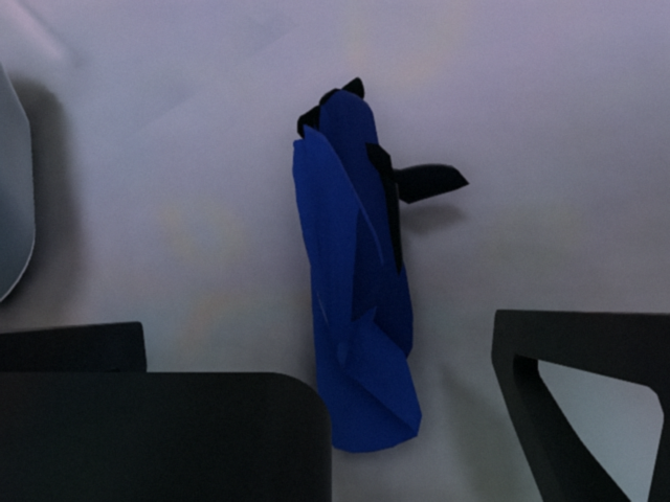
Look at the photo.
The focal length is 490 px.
[request] What is the distance between the camera and the point at 497,312?
[reply] 122 mm, roughly.
[request] What is the distance between the camera and the point at 364,210?
[reply] 176 mm, roughly.
[request] What is the distance between the camera and the point at 381,189?
[reply] 191 mm, roughly.
